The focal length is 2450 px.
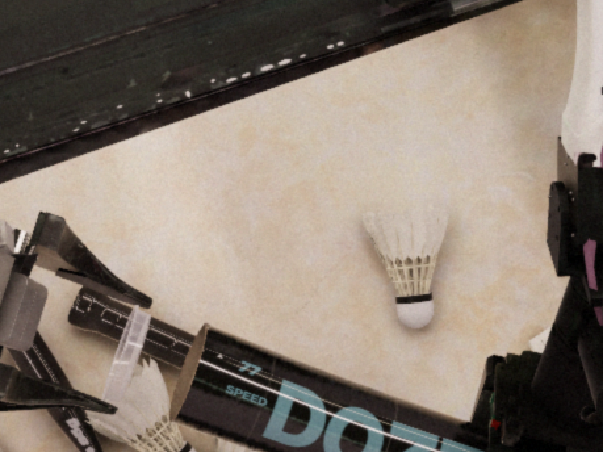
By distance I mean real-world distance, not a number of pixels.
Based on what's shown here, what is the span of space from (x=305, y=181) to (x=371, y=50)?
0.12 m

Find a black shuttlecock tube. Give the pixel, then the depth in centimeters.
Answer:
[290, 410], 156.4 centimeters

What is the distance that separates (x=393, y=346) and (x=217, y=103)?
225 millimetres

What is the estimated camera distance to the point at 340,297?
5.842 ft

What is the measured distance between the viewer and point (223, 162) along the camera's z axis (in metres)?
1.79

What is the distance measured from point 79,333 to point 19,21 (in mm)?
235

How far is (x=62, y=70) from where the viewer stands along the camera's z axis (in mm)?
1792

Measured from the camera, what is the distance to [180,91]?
179.9 centimetres

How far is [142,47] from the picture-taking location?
1799mm

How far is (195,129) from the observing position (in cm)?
179.6

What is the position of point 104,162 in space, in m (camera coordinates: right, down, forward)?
(-0.144, -0.047, 1.787)

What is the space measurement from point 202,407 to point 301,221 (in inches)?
10.53

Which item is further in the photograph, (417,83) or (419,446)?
(417,83)

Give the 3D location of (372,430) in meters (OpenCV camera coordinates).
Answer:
(0.046, 0.131, 1.574)

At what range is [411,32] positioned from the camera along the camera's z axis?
1841 millimetres

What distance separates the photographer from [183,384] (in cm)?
161.5

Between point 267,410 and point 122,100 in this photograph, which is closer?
point 267,410
